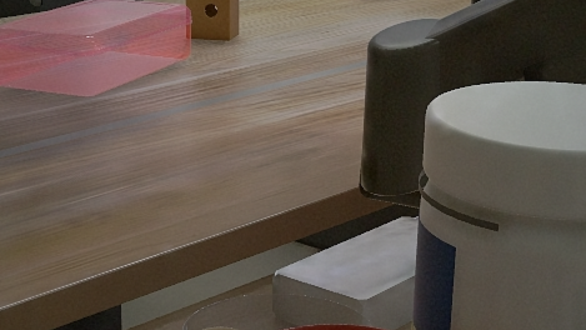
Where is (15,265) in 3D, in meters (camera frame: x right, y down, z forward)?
(-0.171, 0.062, 0.857)

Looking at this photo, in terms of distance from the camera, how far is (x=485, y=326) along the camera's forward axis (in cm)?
54.5

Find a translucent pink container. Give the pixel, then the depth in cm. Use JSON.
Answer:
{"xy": [68, 63], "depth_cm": 126.5}

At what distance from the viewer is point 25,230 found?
92.0cm

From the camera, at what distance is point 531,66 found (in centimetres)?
76.2

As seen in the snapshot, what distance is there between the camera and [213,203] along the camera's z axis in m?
0.982

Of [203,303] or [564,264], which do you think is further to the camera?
[203,303]

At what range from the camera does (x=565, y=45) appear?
2.495ft

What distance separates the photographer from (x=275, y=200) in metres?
0.989

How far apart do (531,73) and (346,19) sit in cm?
92.5

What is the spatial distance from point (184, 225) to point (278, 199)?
8.7 centimetres

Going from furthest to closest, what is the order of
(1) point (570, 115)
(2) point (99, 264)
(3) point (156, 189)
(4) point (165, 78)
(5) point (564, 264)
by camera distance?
(4) point (165, 78) > (3) point (156, 189) > (2) point (99, 264) > (1) point (570, 115) > (5) point (564, 264)

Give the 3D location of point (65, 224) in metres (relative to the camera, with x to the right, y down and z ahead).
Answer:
(-0.153, 0.040, 0.934)

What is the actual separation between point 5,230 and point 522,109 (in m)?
0.456

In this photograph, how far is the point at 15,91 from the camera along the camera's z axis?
129.8cm

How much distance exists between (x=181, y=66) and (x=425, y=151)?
865mm

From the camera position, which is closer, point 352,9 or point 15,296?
point 15,296

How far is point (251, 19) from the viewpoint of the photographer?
65.75 inches
